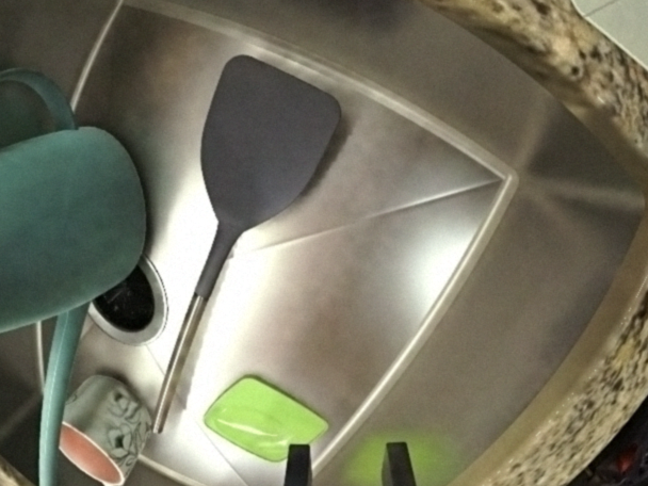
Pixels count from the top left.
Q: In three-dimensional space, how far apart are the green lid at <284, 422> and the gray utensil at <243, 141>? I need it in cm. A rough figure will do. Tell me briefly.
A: Around 27 cm, point to point.
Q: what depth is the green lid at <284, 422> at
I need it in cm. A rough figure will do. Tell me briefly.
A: About 29 cm.
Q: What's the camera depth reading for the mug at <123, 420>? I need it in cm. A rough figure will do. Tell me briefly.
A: The mug at <123, 420> sits about 25 cm away.
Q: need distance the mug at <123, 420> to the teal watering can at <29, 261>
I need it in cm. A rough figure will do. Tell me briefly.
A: It comes to 22 cm.
